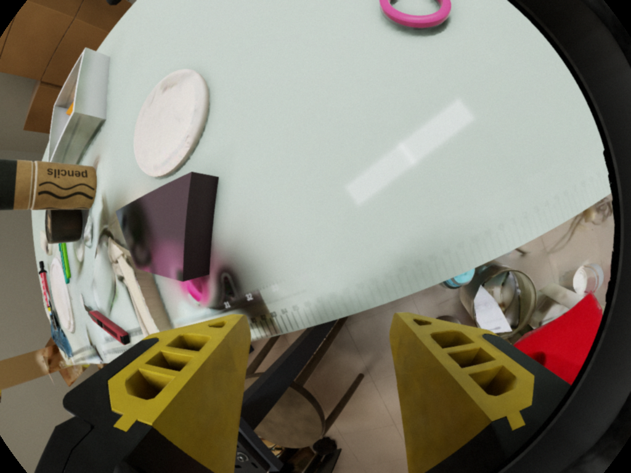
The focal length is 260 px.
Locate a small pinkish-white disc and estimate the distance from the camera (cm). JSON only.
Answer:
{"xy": [161, 116], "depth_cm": 19.9}

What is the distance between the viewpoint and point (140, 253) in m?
0.193

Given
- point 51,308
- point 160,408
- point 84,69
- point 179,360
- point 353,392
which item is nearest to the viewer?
point 160,408

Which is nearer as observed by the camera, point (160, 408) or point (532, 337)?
point (160, 408)

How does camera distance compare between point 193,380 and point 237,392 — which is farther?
point 237,392

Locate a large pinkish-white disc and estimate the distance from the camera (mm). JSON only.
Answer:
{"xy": [56, 273], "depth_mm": 377}

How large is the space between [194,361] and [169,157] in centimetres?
20.3

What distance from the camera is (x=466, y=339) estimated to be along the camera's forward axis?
2.51 inches

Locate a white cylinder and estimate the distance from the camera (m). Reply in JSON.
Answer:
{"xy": [590, 277], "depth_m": 0.514}

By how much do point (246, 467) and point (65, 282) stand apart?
490mm

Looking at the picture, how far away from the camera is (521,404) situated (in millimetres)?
31

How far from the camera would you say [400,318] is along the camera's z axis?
84 millimetres

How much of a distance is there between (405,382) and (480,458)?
46 mm

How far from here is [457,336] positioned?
0.069m

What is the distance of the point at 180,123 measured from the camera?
19.0 cm

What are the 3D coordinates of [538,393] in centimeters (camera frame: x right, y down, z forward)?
(4.7, 3.3, 3.2)

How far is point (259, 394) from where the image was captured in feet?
1.170

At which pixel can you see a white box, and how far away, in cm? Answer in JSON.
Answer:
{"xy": [61, 140], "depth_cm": 23.7}

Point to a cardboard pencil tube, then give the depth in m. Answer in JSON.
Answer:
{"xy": [37, 194], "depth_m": 0.187}

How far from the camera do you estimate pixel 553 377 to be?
0.114ft

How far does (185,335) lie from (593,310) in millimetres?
924

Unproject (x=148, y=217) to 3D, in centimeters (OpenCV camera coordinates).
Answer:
(-14.2, -1.6, 18.6)

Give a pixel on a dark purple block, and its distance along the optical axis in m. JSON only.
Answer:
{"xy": [159, 231], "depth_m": 0.181}
